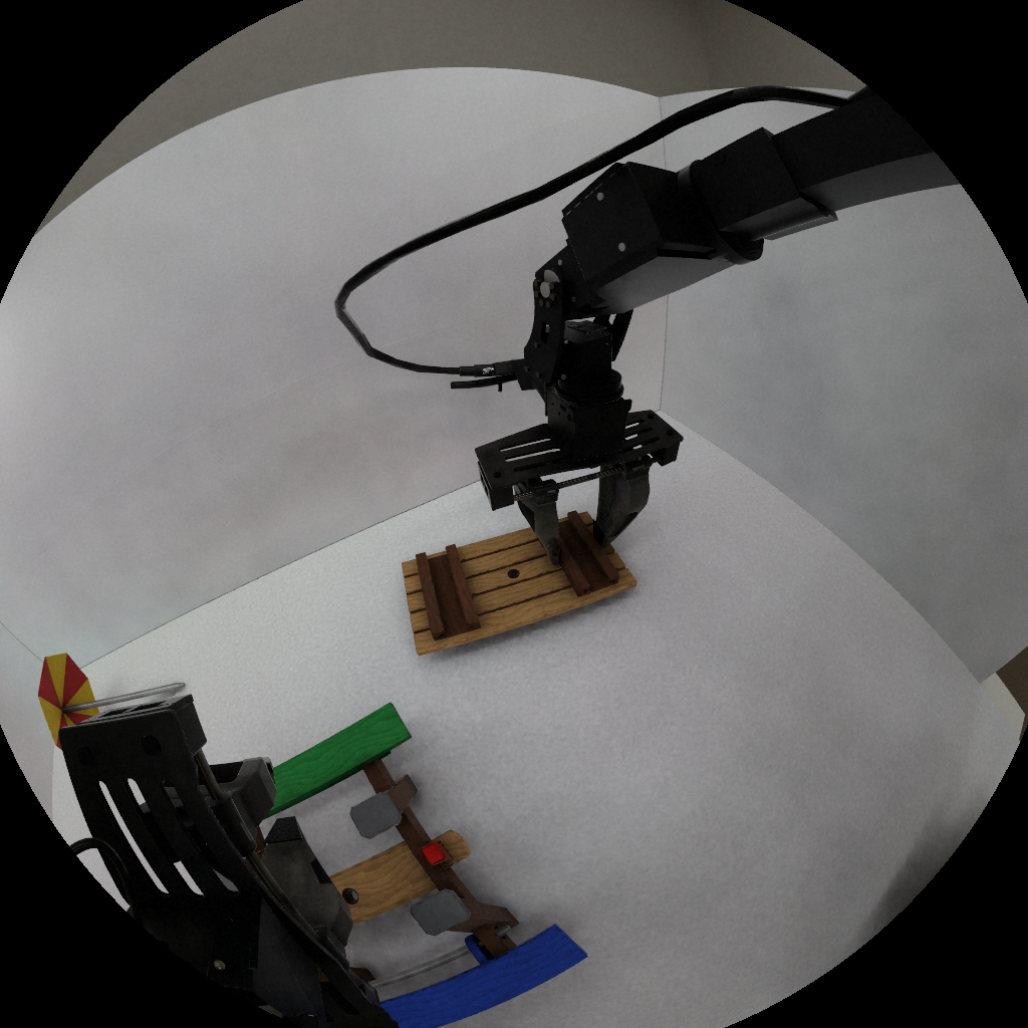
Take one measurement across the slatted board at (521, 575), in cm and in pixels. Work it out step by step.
Actual size ≈ 18.8 cm
Endpoints: (408, 607), (614, 550)
Size in pixels = √((614 - 408)² + (607 - 550)²) = 214 px
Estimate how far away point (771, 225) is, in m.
0.083
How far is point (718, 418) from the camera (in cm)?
44.8
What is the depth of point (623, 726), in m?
0.245
